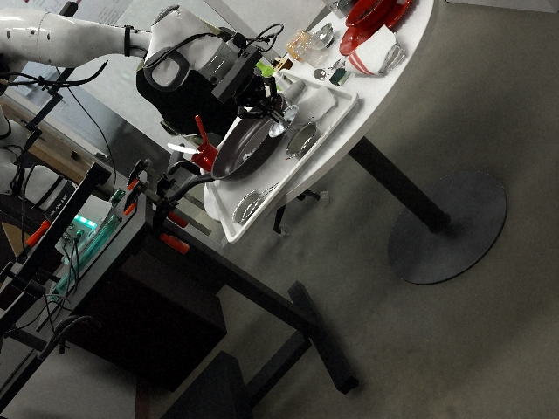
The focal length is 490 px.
Compared with the red striped towel @ column 380, row 59, is the clear measuring jug @ column 315, row 58 farther from the camera?
yes

If I'm looking through this camera, how far away is the red bowl @ column 372, row 19?
roughly 1.26 m

What depth does the camera see the point at column 317, row 326 at?
roughly 1.77 m

Depth of the point at column 555, row 238 from the viewer?
roughly 1.40 m

I need the actual distance from the clear measuring jug @ column 315, row 58 to the red striped towel @ column 380, row 59, not the on-screen one.
roughly 0.39 m

What is the distance between the camera and the point at column 163, row 382?
roughly 2.49 m

Work out how far the point at column 393, row 385 is from the camera's viewpoint.
roughly 1.52 m

From the camera's point of view, is the point at column 411, row 135 more than 5 m away?
no

